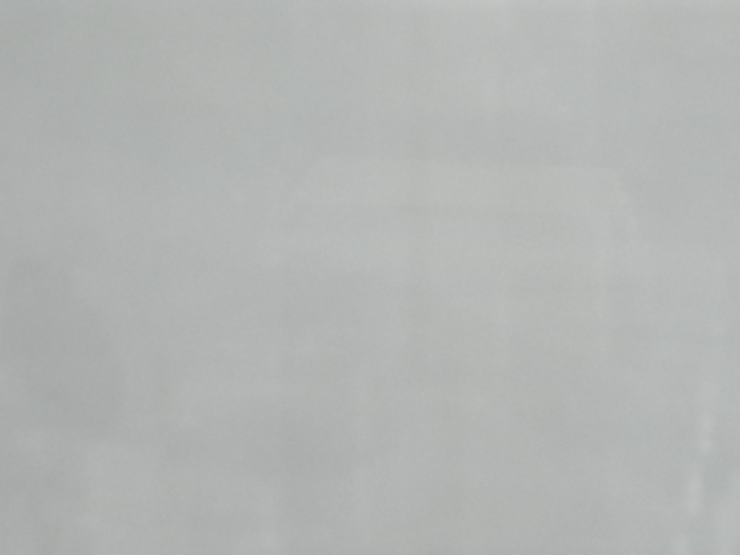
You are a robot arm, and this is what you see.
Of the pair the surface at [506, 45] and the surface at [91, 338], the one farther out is the surface at [91, 338].
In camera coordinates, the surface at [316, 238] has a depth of 0.100 metres.
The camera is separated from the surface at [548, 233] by 0.097 metres.
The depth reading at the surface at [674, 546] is 0.116 metres.
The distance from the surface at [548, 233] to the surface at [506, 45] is 0.019 metres.
